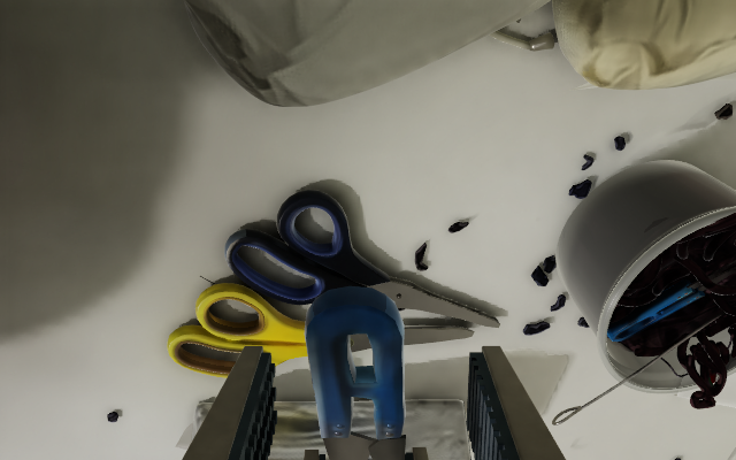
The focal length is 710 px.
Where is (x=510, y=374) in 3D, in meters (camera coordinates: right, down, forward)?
(0.030, 0.030, 0.148)

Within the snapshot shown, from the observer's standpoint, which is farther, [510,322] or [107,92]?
[510,322]

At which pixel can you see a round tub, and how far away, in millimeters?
(679,200), 418 millimeters

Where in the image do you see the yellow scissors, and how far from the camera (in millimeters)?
(213, 335), 454 millimeters

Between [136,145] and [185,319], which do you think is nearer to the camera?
[136,145]

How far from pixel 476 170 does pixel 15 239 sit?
0.892 ft

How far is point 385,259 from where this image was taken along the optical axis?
46.1cm

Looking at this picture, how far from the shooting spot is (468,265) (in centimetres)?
47.9

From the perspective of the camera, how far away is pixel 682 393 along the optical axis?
1.963 feet

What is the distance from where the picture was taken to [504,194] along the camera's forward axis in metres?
0.453

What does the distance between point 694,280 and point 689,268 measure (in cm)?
3.2

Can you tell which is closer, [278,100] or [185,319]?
[278,100]

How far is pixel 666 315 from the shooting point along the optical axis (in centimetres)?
46.5

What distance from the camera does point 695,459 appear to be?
2.216 ft

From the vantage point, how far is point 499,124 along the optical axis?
42.3cm

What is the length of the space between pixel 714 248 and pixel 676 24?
0.142m

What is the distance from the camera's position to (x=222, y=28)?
0.302 metres

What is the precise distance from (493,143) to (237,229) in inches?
6.44

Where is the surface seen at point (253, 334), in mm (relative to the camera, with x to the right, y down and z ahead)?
(-74, 67, 458)

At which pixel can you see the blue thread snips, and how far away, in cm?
[380,383], 17.5 cm
